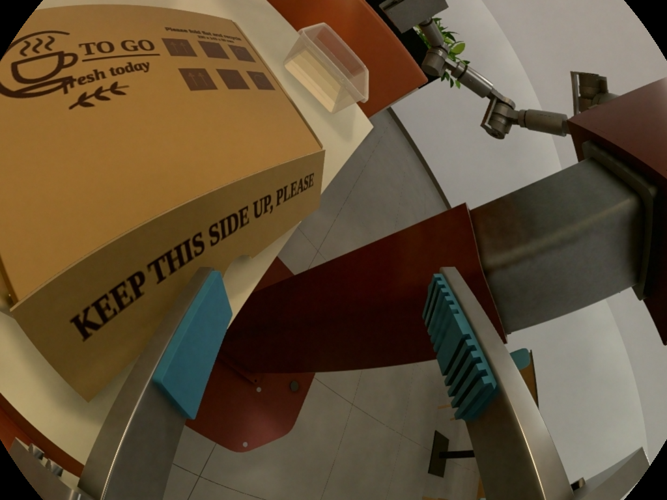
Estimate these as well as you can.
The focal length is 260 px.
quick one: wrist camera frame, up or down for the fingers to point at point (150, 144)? up
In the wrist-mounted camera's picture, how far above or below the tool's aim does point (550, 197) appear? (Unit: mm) 4 mm up
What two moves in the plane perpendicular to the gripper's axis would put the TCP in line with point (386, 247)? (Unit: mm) 71 mm right, 107 mm down
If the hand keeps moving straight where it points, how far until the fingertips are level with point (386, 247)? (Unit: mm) ~223 mm
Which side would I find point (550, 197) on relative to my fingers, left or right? right
